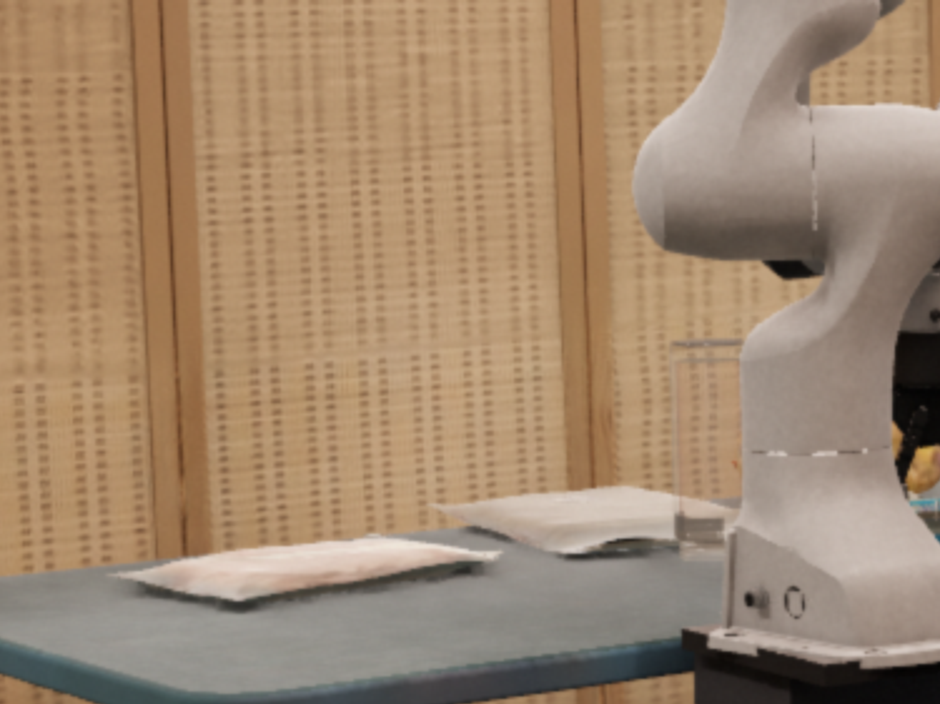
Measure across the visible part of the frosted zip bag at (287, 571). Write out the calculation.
Physical size ≈ 28.3 cm
Endpoints: (153, 588), (468, 549)
Size in the image = √((468 - 153)² + (588 - 549)²) = 317 px
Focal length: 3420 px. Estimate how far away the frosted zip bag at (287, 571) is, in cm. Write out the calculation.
Depth = focal length × physical size / size in the image = 3420 × 28.3 / 317 = 305.3 cm
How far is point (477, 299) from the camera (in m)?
3.637
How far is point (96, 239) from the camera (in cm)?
338.6
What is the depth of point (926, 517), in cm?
295.7
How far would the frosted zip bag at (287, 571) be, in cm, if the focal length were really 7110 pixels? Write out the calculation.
Depth = focal length × physical size / size in the image = 7110 × 28.3 / 317 = 634.7 cm
